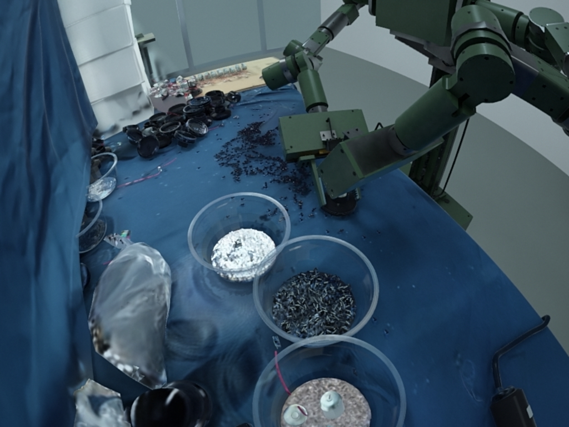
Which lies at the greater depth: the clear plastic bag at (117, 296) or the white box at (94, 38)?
The farther one is the white box.

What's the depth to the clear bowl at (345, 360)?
Approximately 260 millimeters.

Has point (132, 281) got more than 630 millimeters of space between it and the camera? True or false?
false

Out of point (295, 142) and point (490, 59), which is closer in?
Point (490, 59) is nearer the lens.

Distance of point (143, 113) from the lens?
Point (143, 113) sits about 795 millimeters away.

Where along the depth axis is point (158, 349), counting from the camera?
About 293 millimeters.

